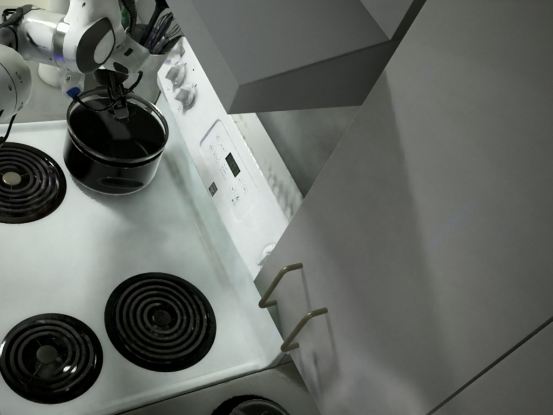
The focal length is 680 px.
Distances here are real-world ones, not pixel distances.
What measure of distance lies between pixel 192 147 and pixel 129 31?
368mm

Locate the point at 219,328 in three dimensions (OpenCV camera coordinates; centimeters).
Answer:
(-12.3, 26.0, 147.1)

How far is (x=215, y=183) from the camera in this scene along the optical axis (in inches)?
59.32

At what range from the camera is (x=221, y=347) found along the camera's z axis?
1.44 metres

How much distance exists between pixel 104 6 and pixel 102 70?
0.524 feet

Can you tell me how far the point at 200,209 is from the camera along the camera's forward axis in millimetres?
1626

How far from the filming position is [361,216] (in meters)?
0.79

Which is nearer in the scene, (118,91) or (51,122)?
(118,91)

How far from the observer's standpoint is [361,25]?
28.76 inches

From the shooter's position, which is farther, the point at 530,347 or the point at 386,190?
the point at 386,190

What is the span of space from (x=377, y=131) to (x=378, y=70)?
7.0 centimetres

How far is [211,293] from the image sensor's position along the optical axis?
1.52 m

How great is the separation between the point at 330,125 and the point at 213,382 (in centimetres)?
56.4

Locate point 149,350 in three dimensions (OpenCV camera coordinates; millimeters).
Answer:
(-265, 299, 1422)

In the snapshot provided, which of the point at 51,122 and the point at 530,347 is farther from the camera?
the point at 51,122

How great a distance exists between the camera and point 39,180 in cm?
153.4

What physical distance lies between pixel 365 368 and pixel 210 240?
0.82 meters

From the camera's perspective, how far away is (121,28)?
132.7cm

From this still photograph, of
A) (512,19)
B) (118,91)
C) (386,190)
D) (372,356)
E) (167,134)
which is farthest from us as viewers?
(167,134)

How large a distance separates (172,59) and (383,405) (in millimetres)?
1095

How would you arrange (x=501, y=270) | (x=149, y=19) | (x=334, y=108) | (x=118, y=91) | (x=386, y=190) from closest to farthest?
1. (x=501, y=270)
2. (x=386, y=190)
3. (x=334, y=108)
4. (x=118, y=91)
5. (x=149, y=19)

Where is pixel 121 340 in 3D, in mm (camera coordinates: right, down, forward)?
(-316, 271, 1393)

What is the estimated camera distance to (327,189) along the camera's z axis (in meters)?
0.83
